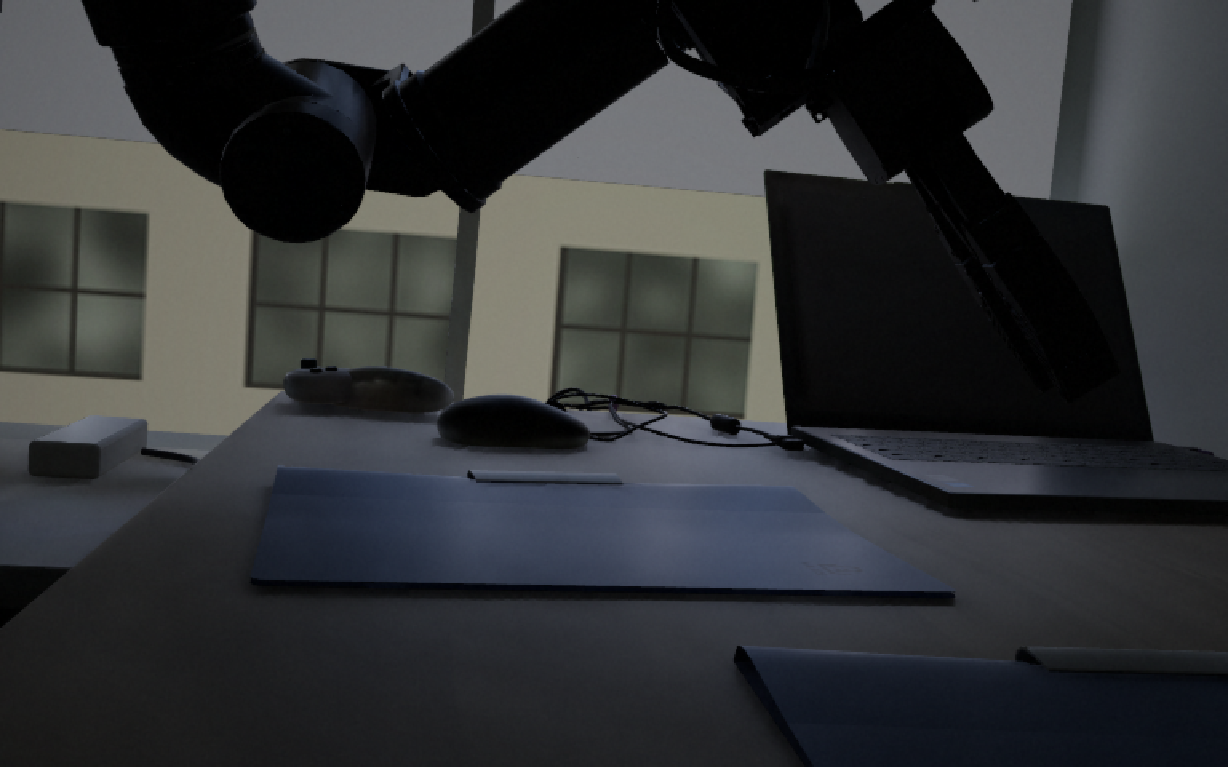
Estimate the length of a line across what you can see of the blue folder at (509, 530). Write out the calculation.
Actual size ≈ 30.8 cm
Edges: (263, 525), (865, 539)
Apparent size = √((865 − 263)² + (539 − 525)²) = 602 px
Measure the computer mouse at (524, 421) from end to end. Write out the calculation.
Actual size ≈ 10.9 cm
Edges: (438, 419), (585, 423)
Apparent size = √((585 − 438)² + (423 − 419)²) = 147 px
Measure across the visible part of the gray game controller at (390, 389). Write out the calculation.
Actual size ≈ 13.8 cm
Edges: (284, 378), (454, 397)
Apparent size = √((454 − 284)² + (397 − 378)²) = 171 px
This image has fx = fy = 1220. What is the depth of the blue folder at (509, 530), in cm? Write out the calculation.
Distance from the camera = focal length × actual size ÷ apparent size = 1220 × 30.8 ÷ 602 = 62.4 cm
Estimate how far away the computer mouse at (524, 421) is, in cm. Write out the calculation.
Distance from the camera = focal length × actual size ÷ apparent size = 1220 × 10.9 ÷ 147 = 90.5 cm
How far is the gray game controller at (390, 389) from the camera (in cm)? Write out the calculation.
Distance from the camera = focal length × actual size ÷ apparent size = 1220 × 13.8 ÷ 171 = 98.5 cm
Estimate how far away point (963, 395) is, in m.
1.065
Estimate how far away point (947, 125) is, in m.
0.537
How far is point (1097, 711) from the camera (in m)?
0.404
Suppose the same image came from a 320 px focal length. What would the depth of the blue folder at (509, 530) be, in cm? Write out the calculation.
Distance from the camera = focal length × actual size ÷ apparent size = 320 × 30.8 ÷ 602 = 16.4 cm
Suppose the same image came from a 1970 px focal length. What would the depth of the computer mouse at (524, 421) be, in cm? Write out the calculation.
Distance from the camera = focal length × actual size ÷ apparent size = 1970 × 10.9 ÷ 147 = 146.1 cm
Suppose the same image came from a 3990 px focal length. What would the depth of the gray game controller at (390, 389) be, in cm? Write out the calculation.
Distance from the camera = focal length × actual size ÷ apparent size = 3990 × 13.8 ÷ 171 = 322.0 cm
